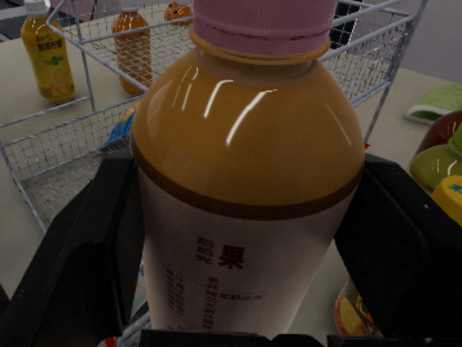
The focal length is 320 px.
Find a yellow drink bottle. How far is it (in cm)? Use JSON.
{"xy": [60, 84], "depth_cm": 53.3}
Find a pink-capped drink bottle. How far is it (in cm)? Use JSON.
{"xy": [219, 214], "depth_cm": 6.4}
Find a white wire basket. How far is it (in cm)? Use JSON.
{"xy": [4, 154], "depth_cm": 36.0}
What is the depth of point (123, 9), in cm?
50.6
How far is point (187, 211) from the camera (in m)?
0.07
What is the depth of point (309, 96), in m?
0.07
